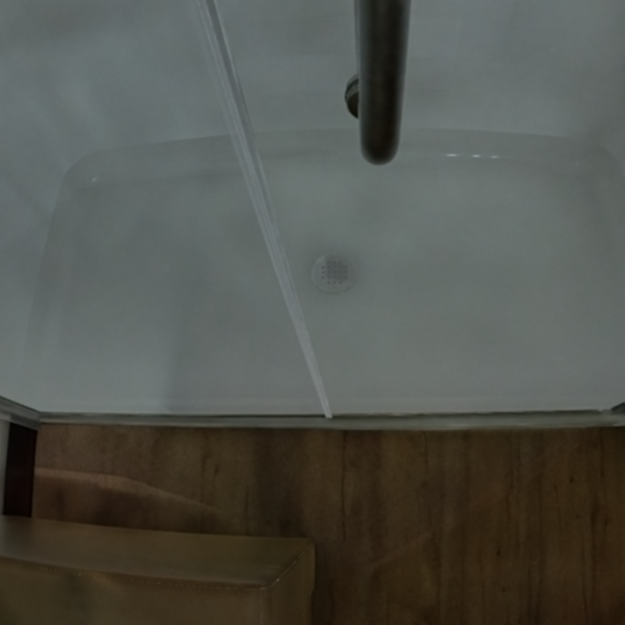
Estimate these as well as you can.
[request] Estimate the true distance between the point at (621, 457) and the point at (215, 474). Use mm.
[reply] around 962 millimetres
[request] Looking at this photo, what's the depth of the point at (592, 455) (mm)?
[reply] around 1087 millimetres
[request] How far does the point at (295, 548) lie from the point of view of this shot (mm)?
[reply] around 774 millimetres
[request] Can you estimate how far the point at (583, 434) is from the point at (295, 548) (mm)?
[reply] around 751 millimetres
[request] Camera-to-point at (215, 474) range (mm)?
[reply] around 1152 millimetres
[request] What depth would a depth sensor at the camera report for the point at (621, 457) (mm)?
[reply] around 1077 millimetres
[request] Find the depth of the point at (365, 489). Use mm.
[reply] around 1112 millimetres
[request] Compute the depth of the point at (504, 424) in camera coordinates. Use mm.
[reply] around 1109 millimetres
